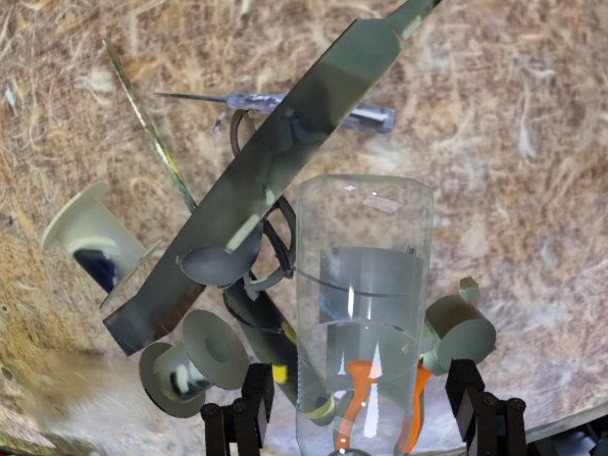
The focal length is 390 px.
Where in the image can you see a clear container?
(386, 247)

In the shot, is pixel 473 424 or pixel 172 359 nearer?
pixel 473 424

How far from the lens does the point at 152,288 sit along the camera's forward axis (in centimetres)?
21.3

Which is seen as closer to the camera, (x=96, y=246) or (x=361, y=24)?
(x=361, y=24)

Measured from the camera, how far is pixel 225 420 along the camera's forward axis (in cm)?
12.1

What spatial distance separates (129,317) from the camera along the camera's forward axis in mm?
226

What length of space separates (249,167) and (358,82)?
0.06 m

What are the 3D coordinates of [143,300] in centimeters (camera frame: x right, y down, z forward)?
(-9.6, 4.3, 21.8)

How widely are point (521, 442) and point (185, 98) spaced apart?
0.21 meters

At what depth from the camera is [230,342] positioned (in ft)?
0.75

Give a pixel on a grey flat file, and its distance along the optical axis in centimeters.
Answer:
[165,294], 21.1 centimeters

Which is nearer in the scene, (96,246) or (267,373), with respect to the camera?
(267,373)

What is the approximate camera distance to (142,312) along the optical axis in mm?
221

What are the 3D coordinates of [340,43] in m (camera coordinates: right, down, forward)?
(0.014, -0.077, 0.150)

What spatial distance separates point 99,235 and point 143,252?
0.03 m

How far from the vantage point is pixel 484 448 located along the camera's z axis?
98 mm

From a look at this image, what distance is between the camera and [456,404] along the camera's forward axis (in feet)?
0.43

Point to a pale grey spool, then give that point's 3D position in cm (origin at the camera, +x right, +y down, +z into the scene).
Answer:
(109, 249), at (-10.1, 1.1, 18.6)

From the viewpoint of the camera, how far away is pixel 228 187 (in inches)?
7.16

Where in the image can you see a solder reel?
(166, 365)

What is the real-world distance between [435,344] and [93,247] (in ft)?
0.62
